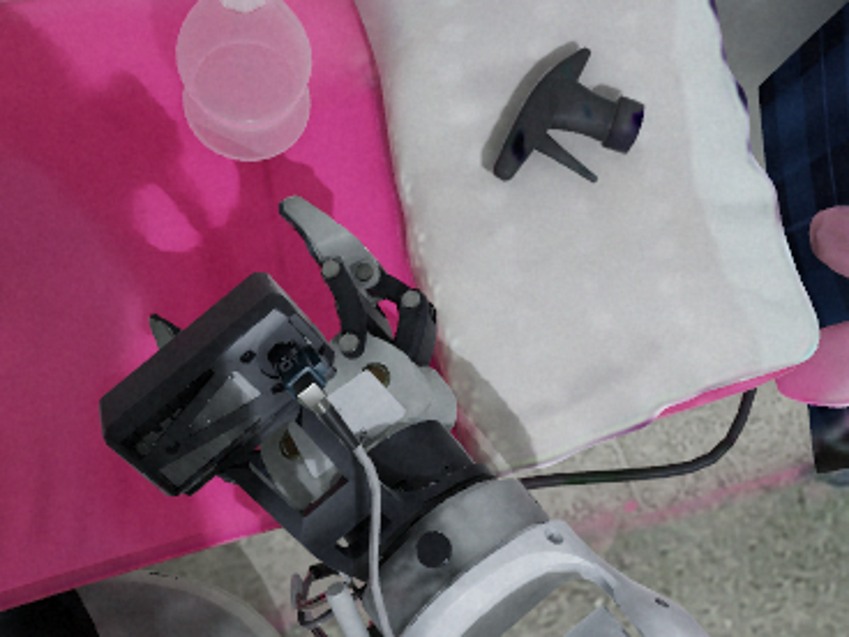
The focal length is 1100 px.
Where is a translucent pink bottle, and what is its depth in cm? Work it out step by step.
Location: (250, 84)
Endpoints: (175, 51), (311, 51)
Span in the image = 311 - 175 = 136 px
True span ≈ 6.5 cm
Depth = focal length · true span / span in the image = 1100 · 6.5 / 136 = 52.6 cm
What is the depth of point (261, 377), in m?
0.334
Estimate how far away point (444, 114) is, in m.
0.592
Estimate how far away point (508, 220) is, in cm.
59.4
